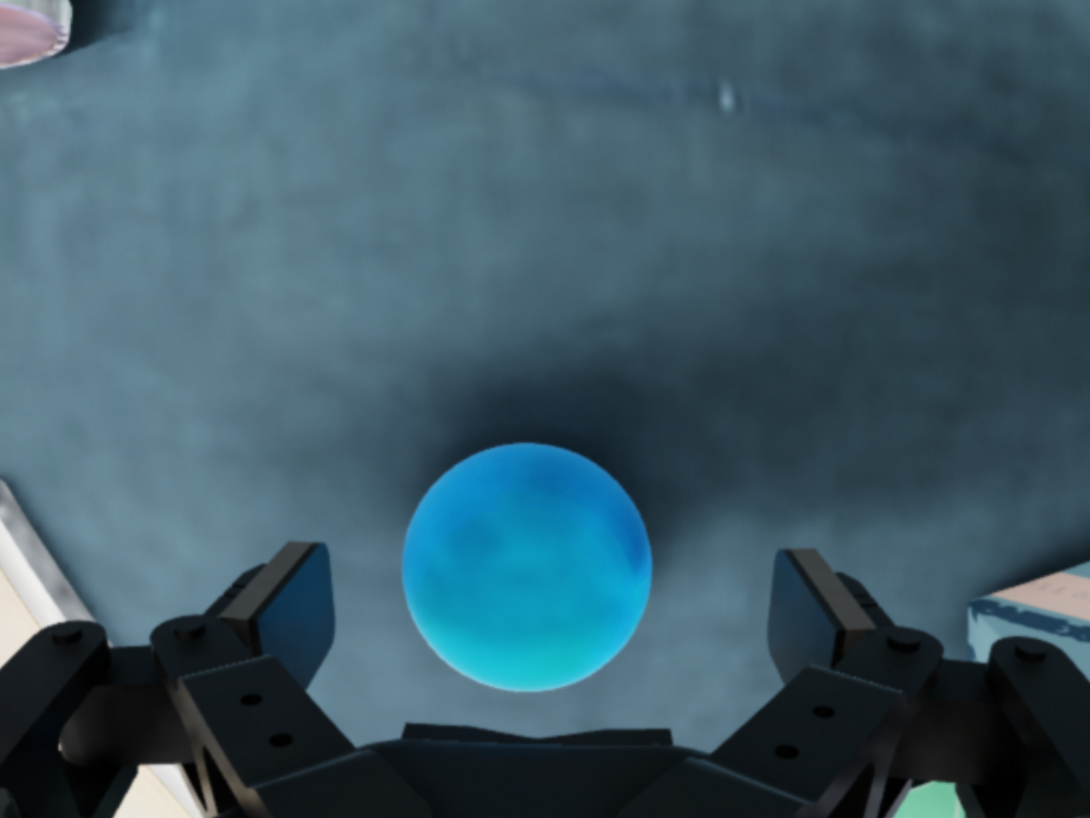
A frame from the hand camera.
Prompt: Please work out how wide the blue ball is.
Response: Approx. 47 mm.

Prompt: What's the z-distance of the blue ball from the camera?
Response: Approx. 134 mm.

